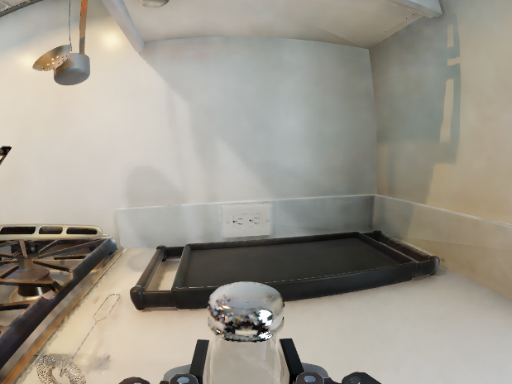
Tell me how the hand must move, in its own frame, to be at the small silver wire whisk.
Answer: 0.145 m left, 0.062 m down and 0.027 m forward
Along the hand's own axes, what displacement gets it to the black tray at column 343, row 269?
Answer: 0.168 m right, 0.029 m down and 0.271 m forward
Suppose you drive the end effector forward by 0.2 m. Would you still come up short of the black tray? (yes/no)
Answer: Yes
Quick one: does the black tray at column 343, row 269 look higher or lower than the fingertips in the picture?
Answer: Higher
